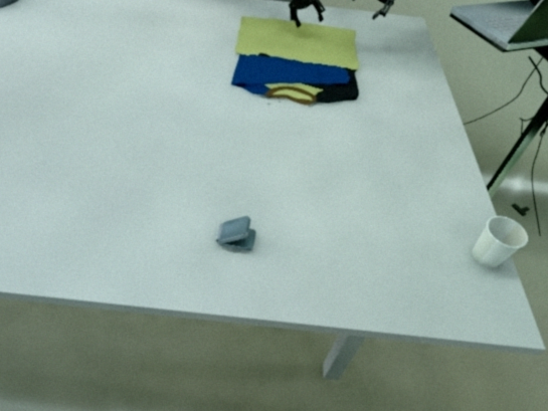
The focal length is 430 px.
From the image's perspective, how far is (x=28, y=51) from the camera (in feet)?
3.775

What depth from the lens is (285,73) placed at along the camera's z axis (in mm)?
1191

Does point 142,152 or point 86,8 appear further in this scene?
point 86,8

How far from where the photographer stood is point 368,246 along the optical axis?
848 millimetres

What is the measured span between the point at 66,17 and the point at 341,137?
93.3cm

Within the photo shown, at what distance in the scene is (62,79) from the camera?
1085 millimetres

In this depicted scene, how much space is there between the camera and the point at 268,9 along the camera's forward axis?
4.765 feet

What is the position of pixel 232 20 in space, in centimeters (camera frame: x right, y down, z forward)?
(-13.4, -59.9, 137.8)

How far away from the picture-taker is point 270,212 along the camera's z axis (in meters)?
0.876

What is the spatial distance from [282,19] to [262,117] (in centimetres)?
52.4

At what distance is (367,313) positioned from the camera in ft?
2.480

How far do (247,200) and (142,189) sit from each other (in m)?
0.219

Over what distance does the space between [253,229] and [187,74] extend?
55.4 centimetres

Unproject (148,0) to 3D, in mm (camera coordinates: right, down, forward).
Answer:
(-422, -688, 1411)

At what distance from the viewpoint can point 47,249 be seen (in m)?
0.761

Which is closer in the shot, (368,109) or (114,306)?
(114,306)

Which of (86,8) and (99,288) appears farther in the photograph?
(86,8)
